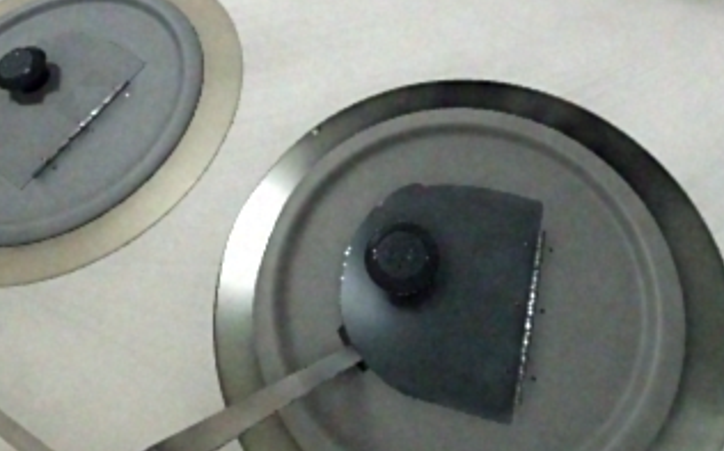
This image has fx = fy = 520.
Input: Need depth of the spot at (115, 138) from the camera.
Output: ~393 mm
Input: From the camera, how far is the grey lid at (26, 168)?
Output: ~394 mm
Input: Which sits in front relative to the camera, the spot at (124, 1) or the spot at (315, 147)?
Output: The spot at (315, 147)
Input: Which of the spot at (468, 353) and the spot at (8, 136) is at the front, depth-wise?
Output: The spot at (468, 353)
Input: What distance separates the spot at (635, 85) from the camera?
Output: ~349 mm
